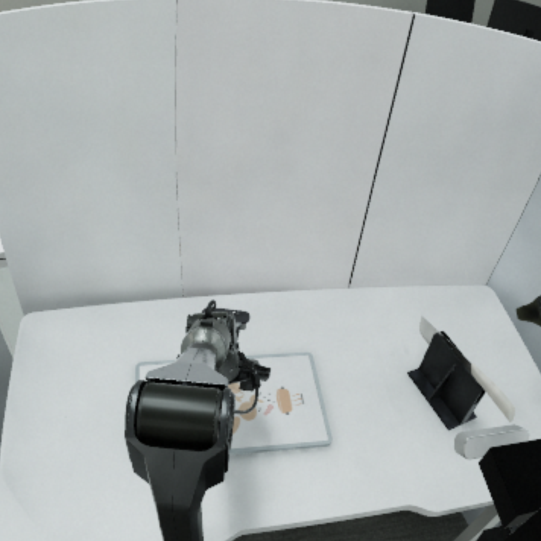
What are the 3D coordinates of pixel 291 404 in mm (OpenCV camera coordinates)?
(39, 258, 991)

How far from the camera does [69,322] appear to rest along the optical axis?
44.45 inches

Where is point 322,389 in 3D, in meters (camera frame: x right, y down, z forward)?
(0.105, 0.239, 1.038)

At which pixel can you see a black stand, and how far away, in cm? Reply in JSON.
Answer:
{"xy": [441, 376], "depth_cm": 102.2}

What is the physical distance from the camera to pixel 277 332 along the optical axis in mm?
1149

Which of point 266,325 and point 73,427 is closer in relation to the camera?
point 73,427

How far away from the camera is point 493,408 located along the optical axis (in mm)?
1034

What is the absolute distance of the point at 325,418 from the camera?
97.2cm

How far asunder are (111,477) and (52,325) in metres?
0.415

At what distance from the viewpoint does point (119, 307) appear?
1173 mm

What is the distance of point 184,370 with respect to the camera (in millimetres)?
505

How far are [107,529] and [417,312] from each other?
2.775 feet

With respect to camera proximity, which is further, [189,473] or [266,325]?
[266,325]

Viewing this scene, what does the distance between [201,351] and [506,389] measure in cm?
80.5

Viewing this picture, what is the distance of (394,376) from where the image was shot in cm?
107.9

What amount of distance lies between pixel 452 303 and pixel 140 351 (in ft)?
2.488

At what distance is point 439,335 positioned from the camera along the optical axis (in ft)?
3.316

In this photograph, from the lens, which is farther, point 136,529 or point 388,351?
point 388,351
